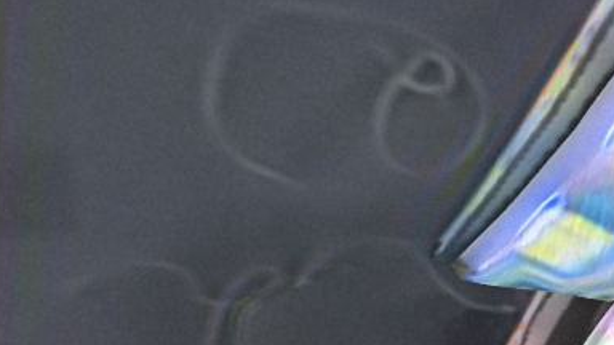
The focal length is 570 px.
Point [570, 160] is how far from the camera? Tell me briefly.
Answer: 18.7 cm from the camera.
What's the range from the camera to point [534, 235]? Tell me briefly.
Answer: Maybe 19.2 cm.
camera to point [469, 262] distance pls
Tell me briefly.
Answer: Roughly 20.3 cm.
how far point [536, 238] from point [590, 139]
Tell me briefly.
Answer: About 3.7 cm.
